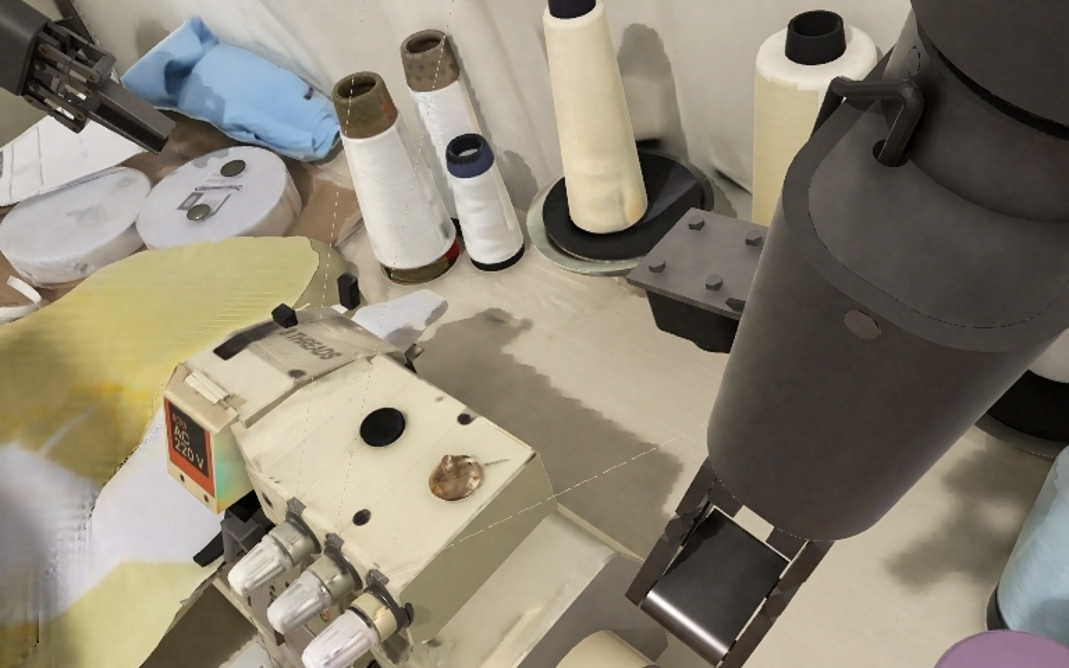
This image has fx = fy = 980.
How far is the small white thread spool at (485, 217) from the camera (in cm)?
84.0
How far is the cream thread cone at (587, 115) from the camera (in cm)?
58.5
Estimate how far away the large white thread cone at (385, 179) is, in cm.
81.1
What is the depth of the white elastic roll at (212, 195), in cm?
97.4
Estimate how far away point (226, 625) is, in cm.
65.0
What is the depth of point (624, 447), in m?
0.687
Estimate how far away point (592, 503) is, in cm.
66.0
